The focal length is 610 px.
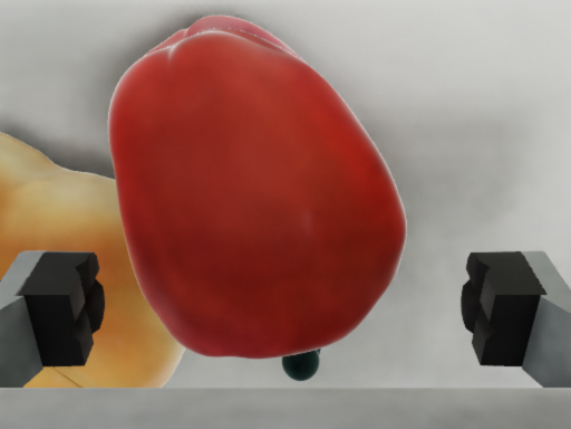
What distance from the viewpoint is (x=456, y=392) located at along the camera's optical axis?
0.081 meters

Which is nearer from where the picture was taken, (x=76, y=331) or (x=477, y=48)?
(x=76, y=331)

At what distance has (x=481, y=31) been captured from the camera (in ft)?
0.532

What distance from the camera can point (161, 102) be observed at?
13.1 cm

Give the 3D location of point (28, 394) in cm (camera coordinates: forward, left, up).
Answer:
(8.0, 3.4, -2.4)

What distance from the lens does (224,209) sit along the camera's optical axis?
129 millimetres

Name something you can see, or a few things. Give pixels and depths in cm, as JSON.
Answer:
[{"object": "red bell pepper", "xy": [263, 199], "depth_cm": 12.8}]

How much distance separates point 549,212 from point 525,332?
8.6cm

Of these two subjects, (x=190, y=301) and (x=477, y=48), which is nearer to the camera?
(x=190, y=301)

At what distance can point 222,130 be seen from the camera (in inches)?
5.12

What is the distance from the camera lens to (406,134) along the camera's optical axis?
17.8cm

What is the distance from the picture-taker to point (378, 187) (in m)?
0.134

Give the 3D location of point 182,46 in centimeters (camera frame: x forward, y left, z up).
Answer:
(13.5, 2.3, 3.7)

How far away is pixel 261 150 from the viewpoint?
12.9 centimetres

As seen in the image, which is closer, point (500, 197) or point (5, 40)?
point (5, 40)

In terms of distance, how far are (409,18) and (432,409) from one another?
0.372ft

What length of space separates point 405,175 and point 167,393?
0.122 m

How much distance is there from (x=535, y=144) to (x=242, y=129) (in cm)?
9.6
